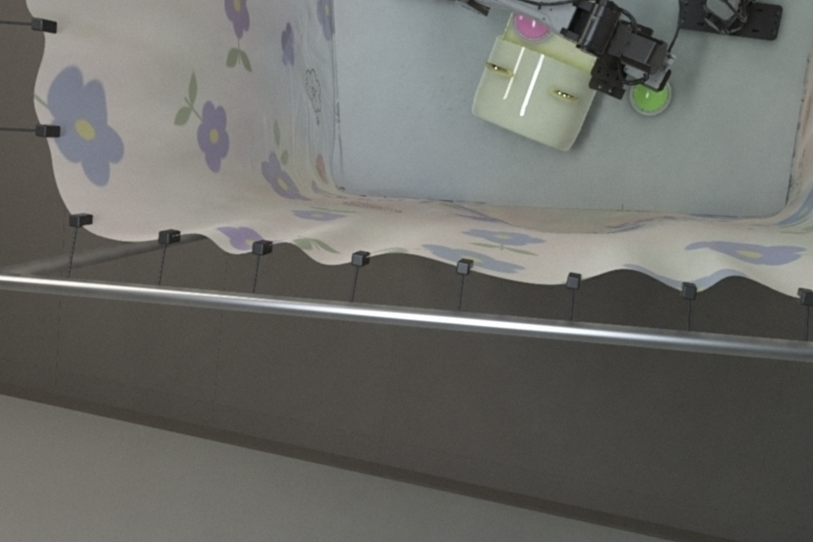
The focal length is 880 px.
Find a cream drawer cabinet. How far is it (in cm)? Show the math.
Pixel: (551, 105)
Endpoints: (488, 61), (590, 105)
Span in the image = √((590 − 488)² + (105 − 61)²) = 111 px
Physical span ≈ 22.1 cm
Distance = focal length × physical span ÷ span in the image = 880 × 22.1 ÷ 111 = 175.2 cm
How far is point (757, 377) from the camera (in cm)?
265.7
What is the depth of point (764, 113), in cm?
182.8
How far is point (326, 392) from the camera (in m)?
2.931
